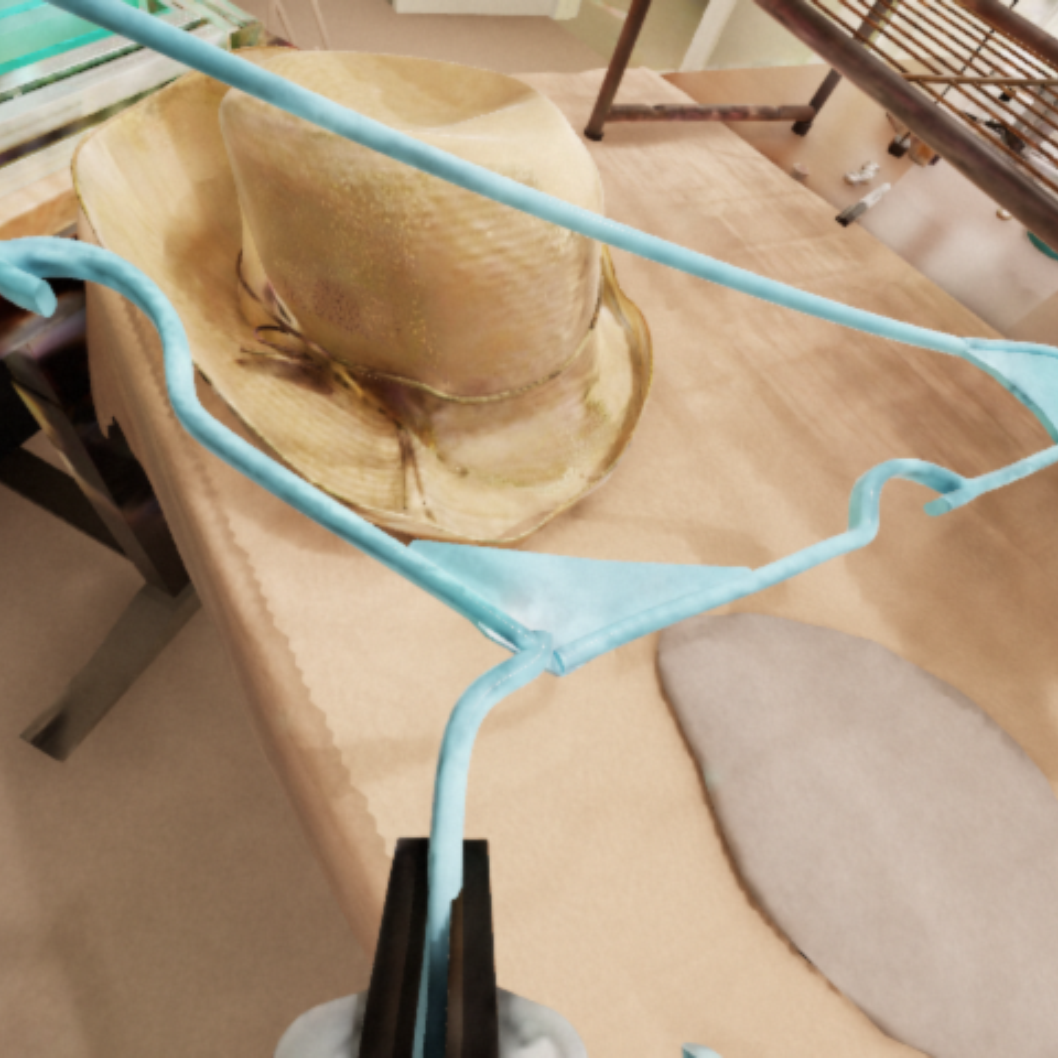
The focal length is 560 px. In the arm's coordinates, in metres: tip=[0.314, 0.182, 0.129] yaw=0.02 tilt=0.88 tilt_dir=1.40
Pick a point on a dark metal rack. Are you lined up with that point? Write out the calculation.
Dark metal rack: pixel (926, 117)
Spot straight below the gripper: (385, 858)
Offset right in the image ≈ 0.245 m
Offset up in the image ≈ 0.337 m
Image right, in the arm's axes = (cos(yaw), sin(yaw)) = (cos(0.02), sin(0.02)) = (1.000, 0.020)
Image up, in the arm's axes = (-sin(yaw), cos(yaw)) = (-0.020, 1.000)
Move = offset right * image right + offset up * image up = 0.245 * (1.000, 0.020) + 0.337 * (-0.020, 1.000) = (0.238, 0.342) m
Goal = tip + move = (0.314, 0.182) + (0.238, 0.342) = (0.552, 0.524) m
Length of the move = sqrt(0.238^2 + 0.342^2) = 0.417 m
Lined up (within 0.02 m)? 0.417 >= 0.02, so no
